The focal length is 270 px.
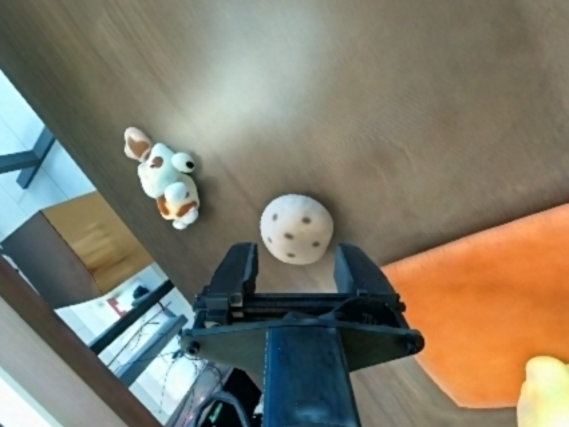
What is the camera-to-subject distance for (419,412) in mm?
252

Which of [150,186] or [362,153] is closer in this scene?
[362,153]

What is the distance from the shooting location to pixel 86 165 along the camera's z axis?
10.92 inches

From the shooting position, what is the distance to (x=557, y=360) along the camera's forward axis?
167mm

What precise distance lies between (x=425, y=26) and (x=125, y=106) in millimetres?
223

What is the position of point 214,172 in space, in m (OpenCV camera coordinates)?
(-0.058, -0.034, 0.226)

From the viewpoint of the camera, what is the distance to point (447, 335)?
0.198 m

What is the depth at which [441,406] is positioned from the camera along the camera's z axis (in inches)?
9.44

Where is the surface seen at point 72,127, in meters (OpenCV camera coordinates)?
(-0.204, -0.081, 0.263)

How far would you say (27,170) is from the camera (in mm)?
1501

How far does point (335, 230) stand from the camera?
0.683ft

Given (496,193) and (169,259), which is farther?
(169,259)

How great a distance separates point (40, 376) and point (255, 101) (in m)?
0.266

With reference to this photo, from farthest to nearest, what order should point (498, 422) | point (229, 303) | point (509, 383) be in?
1. point (498, 422)
2. point (509, 383)
3. point (229, 303)

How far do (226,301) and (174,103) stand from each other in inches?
6.58

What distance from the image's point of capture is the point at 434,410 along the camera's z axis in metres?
0.244

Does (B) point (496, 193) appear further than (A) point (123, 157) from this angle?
No

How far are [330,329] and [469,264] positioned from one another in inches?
4.59

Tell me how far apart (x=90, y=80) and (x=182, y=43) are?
0.102 m

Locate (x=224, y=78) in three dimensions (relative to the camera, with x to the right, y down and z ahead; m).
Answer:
(-0.042, -0.093, 0.192)

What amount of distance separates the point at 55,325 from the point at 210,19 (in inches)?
8.86

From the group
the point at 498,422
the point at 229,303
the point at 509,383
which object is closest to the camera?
the point at 229,303

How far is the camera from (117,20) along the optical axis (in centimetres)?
20.4
